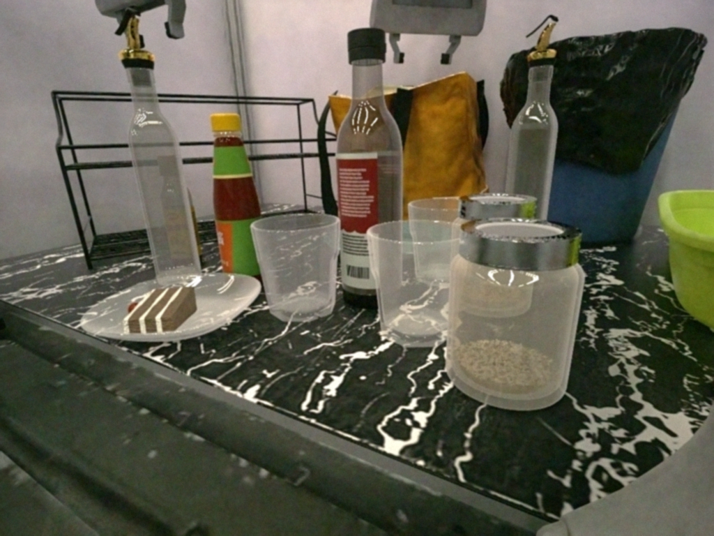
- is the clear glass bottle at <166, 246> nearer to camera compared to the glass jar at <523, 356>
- nope
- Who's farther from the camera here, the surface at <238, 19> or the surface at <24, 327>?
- the surface at <238, 19>
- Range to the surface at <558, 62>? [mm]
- 499 mm
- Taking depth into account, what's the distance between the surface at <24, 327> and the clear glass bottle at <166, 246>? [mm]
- 158 mm
